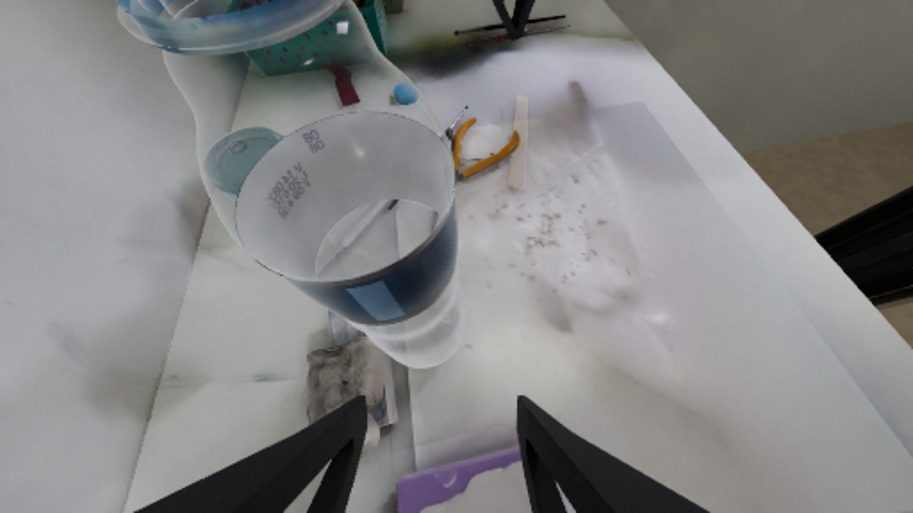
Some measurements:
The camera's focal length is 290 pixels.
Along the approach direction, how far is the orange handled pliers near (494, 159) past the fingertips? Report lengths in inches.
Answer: 8.4
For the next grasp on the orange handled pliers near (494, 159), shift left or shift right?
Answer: right
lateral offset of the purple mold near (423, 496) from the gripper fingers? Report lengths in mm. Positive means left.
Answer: +13
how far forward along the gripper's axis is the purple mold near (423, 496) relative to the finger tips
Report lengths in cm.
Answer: 3.6
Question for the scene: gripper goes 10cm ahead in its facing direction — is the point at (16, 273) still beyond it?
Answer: no
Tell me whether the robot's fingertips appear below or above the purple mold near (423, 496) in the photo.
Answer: above
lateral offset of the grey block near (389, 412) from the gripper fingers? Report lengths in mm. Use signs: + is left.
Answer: +38
